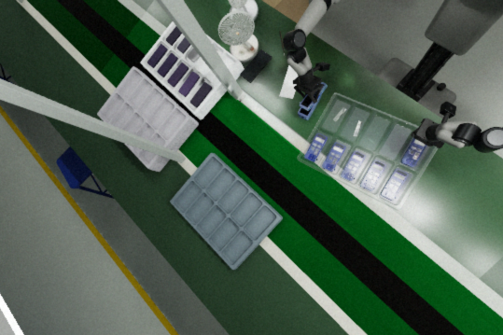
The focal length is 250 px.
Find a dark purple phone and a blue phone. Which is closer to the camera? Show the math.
Dark purple phone: pixel (174, 78), depth ≈ 132.7 cm
Blue phone: pixel (351, 164), depth ≈ 110.5 cm
Compare the depths: 110.5 < 132.7
Closer: blue phone
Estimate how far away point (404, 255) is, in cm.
102.8
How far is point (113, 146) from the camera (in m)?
1.48
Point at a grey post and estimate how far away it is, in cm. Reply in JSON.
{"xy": [186, 16], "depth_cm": 74.7}
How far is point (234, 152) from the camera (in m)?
1.27
